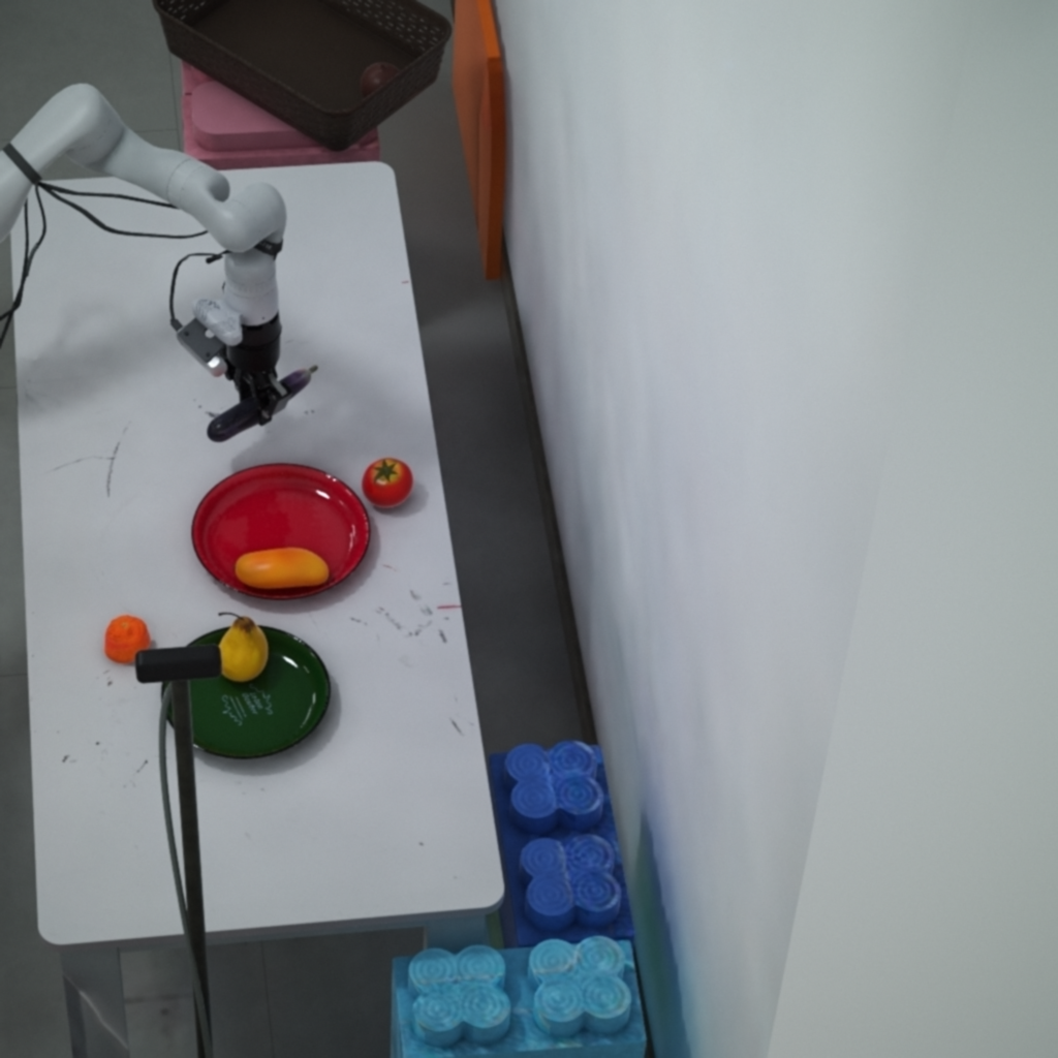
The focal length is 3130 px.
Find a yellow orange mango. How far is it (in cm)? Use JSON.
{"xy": [270, 563], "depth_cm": 431.3}
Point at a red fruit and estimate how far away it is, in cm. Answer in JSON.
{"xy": [390, 484], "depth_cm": 441.7}
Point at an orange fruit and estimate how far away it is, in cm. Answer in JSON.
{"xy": [124, 630], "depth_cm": 423.4}
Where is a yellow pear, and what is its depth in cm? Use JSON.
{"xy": [241, 663], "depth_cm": 420.0}
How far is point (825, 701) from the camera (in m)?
3.15
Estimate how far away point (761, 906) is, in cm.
357.2
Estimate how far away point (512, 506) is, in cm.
523.7
